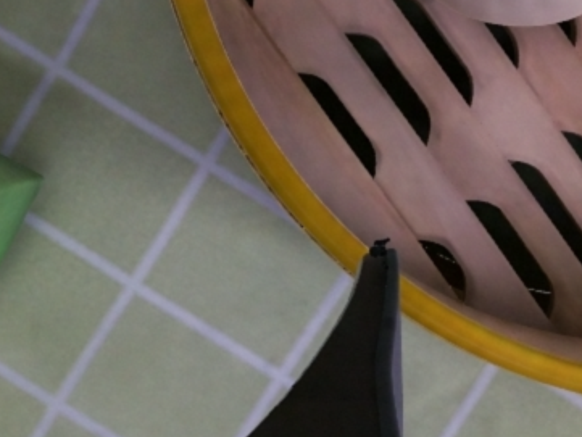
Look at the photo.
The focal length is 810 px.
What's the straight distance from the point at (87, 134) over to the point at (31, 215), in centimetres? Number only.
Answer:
2.7
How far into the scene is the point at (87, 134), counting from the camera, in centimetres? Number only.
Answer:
22.0
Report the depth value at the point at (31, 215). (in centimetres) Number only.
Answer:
22.4
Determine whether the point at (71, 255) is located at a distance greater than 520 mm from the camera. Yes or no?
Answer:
No.
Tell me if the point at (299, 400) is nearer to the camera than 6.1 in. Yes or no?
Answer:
Yes.
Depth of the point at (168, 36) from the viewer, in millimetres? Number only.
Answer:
213
